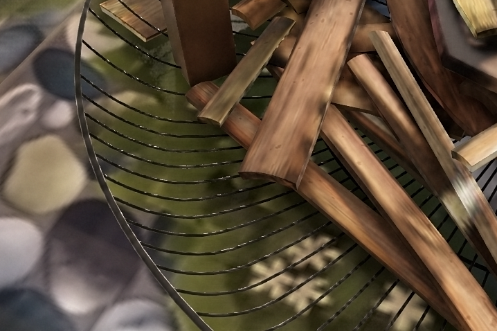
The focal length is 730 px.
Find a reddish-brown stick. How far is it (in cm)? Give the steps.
Location: (355, 226)
Edges: (375, 258), (396, 234)
Size in the image = √((396 − 375)² + (258 − 234)²) = 32 px
Physical size ≈ 1.4 cm
Depth = focal length × physical size / size in the image = 730 × 1.4 / 32 = 31.9 cm
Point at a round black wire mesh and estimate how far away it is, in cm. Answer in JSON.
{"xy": [116, 210], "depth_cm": 28.6}
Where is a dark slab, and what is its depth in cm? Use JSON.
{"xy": [475, 57], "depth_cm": 34.9}
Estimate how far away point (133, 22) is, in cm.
44.0
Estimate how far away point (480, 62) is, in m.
0.346
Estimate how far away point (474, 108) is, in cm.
34.8
